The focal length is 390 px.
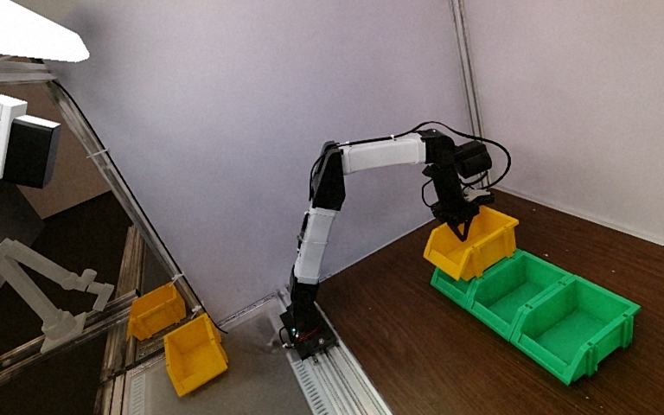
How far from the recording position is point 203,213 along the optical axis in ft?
3.364

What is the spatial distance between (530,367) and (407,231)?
64.8 centimetres

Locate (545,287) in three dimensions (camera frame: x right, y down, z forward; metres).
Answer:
(0.465, 0.174, 0.847)

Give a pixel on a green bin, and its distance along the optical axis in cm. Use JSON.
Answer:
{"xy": [580, 312], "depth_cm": 77.8}

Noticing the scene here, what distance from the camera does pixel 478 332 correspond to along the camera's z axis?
818 mm

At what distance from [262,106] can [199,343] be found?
2.165ft

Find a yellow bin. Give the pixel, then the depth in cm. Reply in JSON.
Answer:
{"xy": [485, 243], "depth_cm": 81.4}

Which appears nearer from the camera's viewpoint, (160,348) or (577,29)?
(577,29)

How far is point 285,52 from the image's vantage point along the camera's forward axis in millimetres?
988

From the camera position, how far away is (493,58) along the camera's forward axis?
110.8 centimetres

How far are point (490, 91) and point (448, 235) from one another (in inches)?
20.95

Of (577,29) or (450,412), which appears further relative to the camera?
(577,29)

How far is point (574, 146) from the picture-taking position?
1.000 m

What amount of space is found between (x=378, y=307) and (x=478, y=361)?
0.926 ft

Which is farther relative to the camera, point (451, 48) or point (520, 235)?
point (451, 48)

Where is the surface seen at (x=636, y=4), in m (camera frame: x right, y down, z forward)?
(0.581, -0.387, 0.741)

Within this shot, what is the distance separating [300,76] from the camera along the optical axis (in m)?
1.020

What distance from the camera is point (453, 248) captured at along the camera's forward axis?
3.067ft

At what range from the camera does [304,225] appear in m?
0.860
